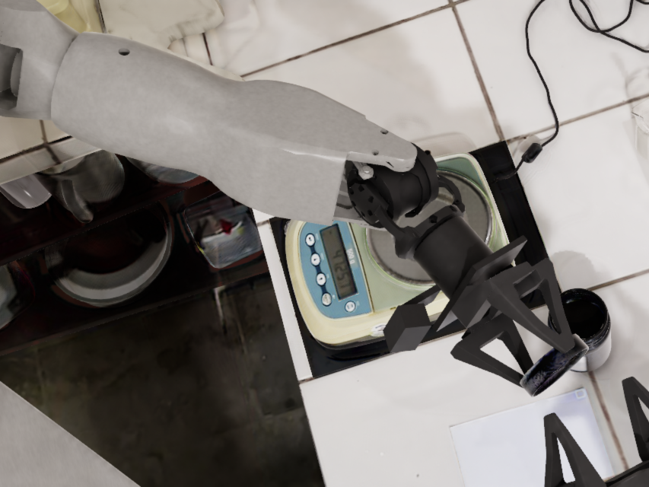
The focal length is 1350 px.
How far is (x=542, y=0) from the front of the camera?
1605 mm

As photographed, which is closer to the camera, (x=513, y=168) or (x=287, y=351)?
(x=513, y=168)

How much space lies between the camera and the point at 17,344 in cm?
239.3

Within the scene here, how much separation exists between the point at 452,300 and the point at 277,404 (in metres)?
1.272

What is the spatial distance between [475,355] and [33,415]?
474 mm

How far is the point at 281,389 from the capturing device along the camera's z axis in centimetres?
241.9

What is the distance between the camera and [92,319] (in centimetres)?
238.4

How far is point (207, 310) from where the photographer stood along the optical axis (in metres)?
2.512

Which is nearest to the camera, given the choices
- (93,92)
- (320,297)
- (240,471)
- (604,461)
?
(93,92)

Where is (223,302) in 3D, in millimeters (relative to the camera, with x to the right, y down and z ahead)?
(-189, 110, 2512)

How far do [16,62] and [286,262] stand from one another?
43.6 cm

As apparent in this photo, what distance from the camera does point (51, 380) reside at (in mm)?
2518

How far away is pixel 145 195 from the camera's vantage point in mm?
2117

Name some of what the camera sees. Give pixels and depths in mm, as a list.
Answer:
- black jar lid [548,376]: 1133 mm
- black cable [536,148]: 1511 mm

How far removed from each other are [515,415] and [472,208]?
0.737 feet

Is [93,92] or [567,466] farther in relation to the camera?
[567,466]

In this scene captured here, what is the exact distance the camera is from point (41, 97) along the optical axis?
123.1 cm

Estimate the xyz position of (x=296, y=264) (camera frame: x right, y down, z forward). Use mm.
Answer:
(-31, 23, 1499)
